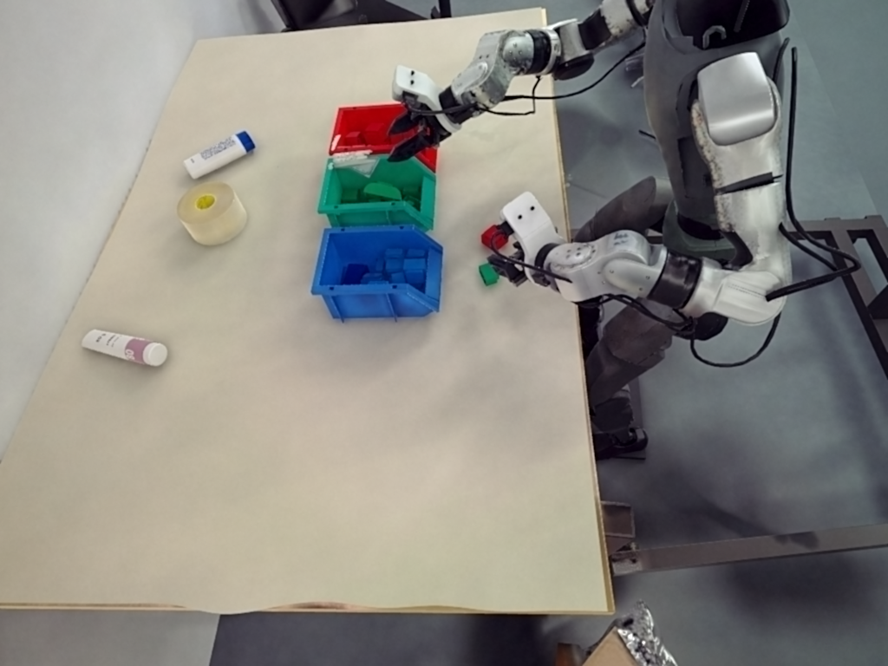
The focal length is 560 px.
width of the tape roll, in cm? Roughly is fine. Return JSON. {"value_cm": 10}
Which is nearest the camera out of the white bottle seen at (196, 162) and the blue bin seen at (337, 244)? Return JSON. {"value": "blue bin"}
Quick one: depth of the tape roll, in cm? Roughly is fine. Return JSON. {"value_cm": 94}
